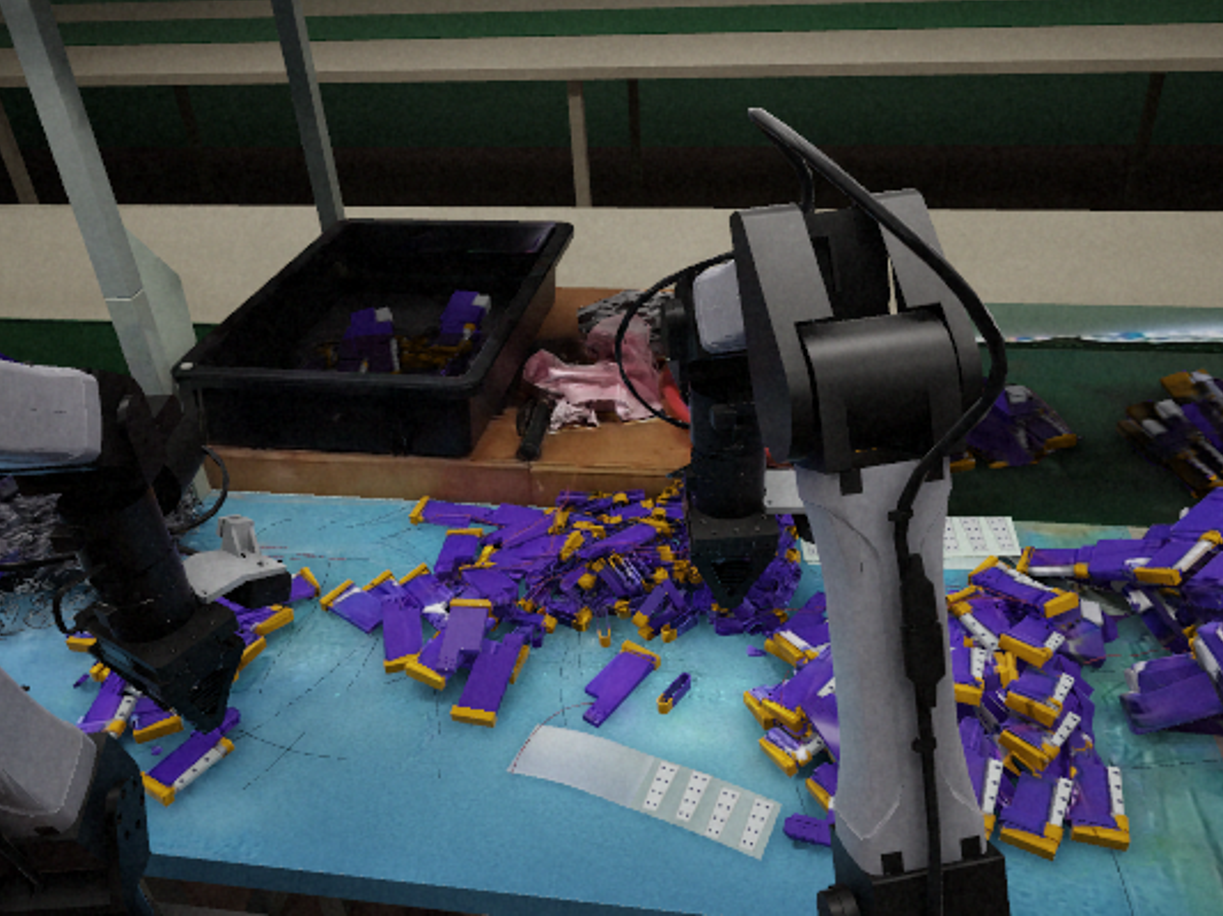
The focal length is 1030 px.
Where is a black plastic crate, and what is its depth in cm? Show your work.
Position in the image: (320, 414)
Edges: (211, 332), (534, 338)
Apparent span = sqrt((534 - 211)^2 + (338 - 332)^2) = 323 px
Actual span: about 34.6 cm
Depth = focal length * actual span / apparent span = 1030 * 34.6 / 323 = 110.3 cm
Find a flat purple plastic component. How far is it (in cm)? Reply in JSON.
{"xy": [622, 676], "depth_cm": 82.9}
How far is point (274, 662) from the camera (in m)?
0.87
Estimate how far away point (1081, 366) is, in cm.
124.6
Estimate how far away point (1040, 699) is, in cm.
74.3
